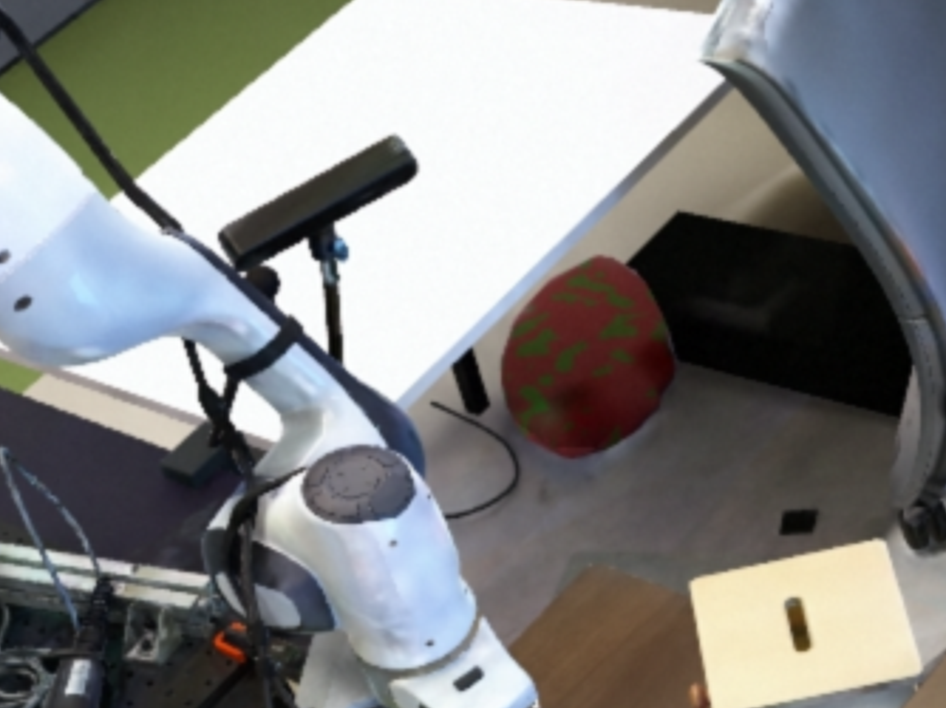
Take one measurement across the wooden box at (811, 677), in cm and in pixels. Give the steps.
True span: about 17.8 cm
Edges: (691, 703), (919, 654)
Span in the image = sqrt((919 - 691)^2 + (703 - 654)^2) = 233 px
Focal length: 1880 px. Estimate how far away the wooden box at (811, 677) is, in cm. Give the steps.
Distance = focal length * true span / span in the image = 1880 * 17.8 / 233 = 143.6 cm
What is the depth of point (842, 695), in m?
1.334
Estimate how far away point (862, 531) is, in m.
2.579
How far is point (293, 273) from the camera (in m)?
2.126
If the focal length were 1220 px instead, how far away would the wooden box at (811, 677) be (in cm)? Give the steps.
Distance = focal length * true span / span in the image = 1220 * 17.8 / 233 = 93.2 cm
